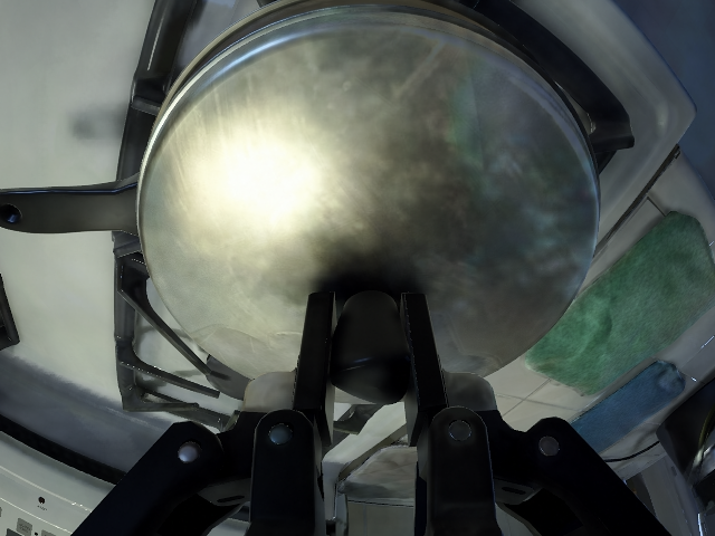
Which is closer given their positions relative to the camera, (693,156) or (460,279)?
(460,279)

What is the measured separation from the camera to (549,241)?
9.8cm

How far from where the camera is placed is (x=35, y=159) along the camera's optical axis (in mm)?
178

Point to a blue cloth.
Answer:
(632, 402)

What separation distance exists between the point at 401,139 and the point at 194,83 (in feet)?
0.175

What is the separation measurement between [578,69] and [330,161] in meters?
0.161

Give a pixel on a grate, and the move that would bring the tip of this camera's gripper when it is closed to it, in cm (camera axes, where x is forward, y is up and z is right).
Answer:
[126, 287], offset (11.1, 0.0, -16.0)

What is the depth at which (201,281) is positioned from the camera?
0.351 feet

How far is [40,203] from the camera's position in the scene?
11.8cm

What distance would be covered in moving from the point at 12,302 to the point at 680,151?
23.10 inches

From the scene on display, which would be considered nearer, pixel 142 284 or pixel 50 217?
pixel 50 217

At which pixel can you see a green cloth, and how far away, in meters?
(638, 288), 0.241 meters

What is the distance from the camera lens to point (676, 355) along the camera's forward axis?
1.051ft

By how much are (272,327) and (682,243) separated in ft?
1.009

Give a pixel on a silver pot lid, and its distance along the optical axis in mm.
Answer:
[451,214], 89 mm

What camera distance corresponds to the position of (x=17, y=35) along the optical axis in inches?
4.90

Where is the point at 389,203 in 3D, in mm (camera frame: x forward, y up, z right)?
(87, 15, 8)

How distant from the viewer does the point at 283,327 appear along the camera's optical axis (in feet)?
0.377

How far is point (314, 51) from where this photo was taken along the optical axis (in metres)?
0.070

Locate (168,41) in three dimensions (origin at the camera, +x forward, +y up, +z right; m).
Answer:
(0.144, 0.112, -0.094)

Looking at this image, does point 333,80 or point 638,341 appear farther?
point 638,341
